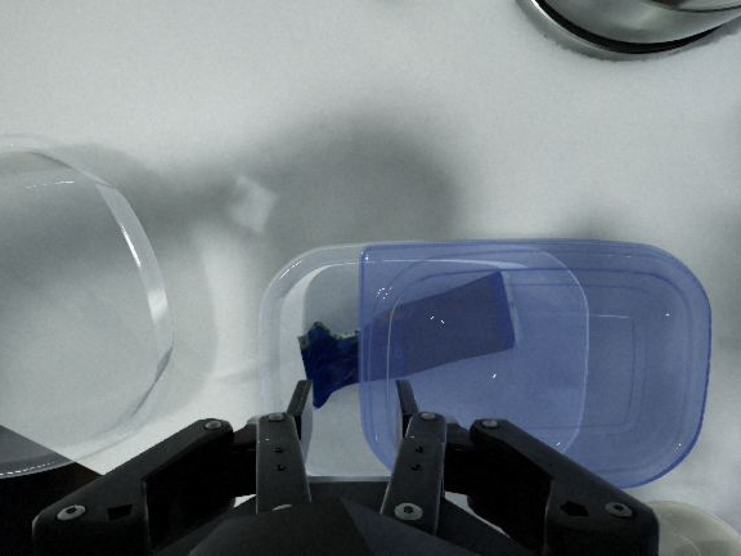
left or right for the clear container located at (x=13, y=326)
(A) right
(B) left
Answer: (B) left
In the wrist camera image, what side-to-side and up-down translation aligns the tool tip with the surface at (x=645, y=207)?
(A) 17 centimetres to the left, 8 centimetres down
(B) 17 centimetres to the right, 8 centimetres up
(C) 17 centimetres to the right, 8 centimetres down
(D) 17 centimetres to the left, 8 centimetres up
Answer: (B) 17 centimetres to the right, 8 centimetres up
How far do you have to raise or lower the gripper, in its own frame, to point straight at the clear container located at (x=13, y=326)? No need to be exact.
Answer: 1 centimetre up.
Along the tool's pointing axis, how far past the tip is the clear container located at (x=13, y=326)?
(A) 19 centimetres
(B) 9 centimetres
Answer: (B) 9 centimetres
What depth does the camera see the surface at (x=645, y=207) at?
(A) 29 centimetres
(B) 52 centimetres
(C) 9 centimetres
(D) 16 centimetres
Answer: (A) 29 centimetres
